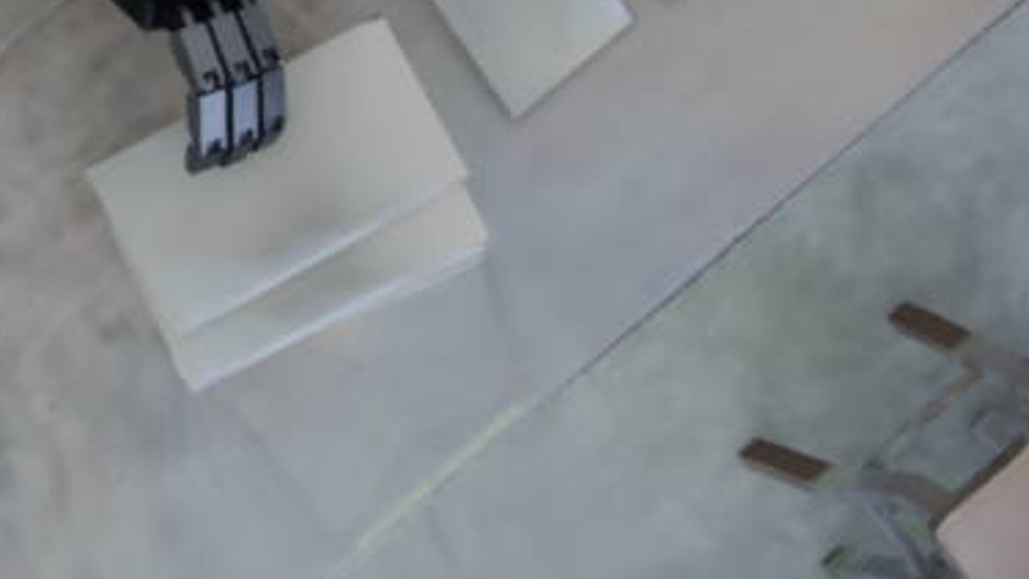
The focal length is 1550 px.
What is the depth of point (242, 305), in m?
1.426
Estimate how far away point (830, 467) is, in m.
2.294
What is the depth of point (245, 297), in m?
1.425
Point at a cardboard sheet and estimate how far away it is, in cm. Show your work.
Location: (325, 168)
Opposite edges: (132, 255), (424, 95)
Size in the image = √((424 - 132)² + (255 - 95)²) = 333 px
True size ≈ 30.9 cm
Distance from the camera = focal length · true size / size in the image = 1550 · 30.9 / 333 = 143.8 cm
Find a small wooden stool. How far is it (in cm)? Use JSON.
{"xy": [1024, 550], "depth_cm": 197.3}
